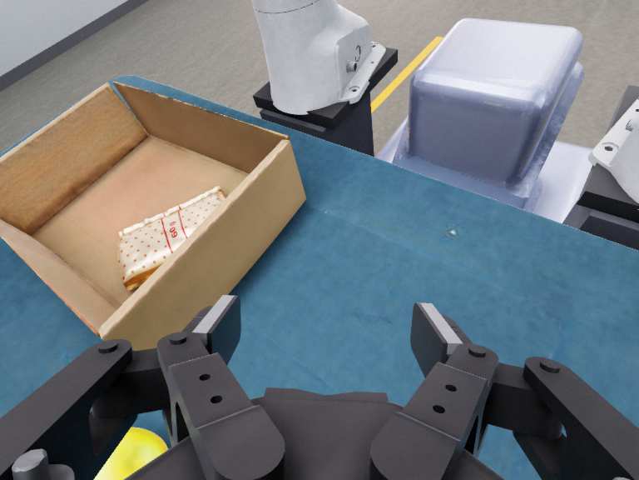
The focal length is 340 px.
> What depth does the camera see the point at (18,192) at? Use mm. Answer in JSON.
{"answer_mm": 480}
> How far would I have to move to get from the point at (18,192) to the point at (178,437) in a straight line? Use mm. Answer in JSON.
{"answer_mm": 571}
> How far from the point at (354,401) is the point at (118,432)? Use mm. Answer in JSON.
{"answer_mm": 68}
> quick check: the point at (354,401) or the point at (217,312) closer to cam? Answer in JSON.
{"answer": "point at (354,401)"}
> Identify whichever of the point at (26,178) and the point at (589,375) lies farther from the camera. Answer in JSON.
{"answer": "point at (26,178)"}
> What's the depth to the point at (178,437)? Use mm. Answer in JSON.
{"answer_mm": 83}
